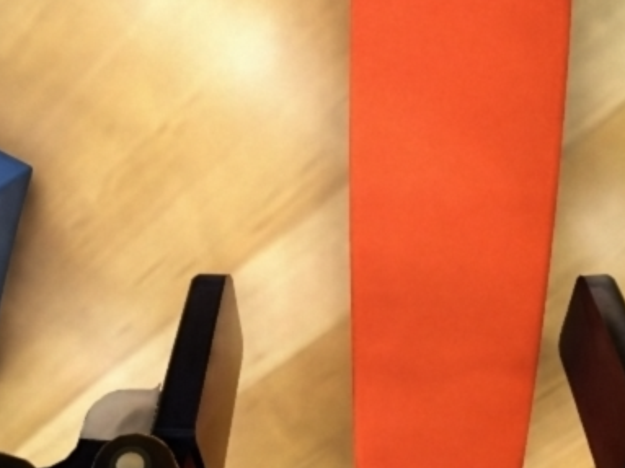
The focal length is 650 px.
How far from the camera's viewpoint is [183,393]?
0.094 m

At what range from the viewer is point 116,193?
15.3 centimetres

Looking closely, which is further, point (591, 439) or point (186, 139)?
point (186, 139)

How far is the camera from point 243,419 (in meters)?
0.175

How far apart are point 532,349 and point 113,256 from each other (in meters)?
0.102

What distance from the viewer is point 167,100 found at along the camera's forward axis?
5.67 inches

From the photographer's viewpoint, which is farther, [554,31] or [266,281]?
[266,281]

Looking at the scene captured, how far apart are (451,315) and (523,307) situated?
14 mm

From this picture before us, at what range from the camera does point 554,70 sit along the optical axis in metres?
0.100

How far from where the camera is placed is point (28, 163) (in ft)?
0.499

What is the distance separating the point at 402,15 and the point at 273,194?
0.062 m

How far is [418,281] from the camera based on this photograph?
0.115 metres

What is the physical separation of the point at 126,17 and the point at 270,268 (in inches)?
2.68

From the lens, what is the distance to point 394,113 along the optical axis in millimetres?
104

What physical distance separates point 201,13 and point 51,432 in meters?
0.132

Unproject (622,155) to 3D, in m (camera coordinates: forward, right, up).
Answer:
(0.141, 0.073, 0.018)

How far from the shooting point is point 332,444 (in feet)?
0.579

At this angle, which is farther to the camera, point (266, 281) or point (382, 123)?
point (266, 281)

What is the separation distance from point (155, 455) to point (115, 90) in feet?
0.300

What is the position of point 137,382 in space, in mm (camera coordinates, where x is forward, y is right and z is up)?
(173, -48, -41)

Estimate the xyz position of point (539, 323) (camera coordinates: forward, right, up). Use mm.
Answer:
(117, 42, -17)
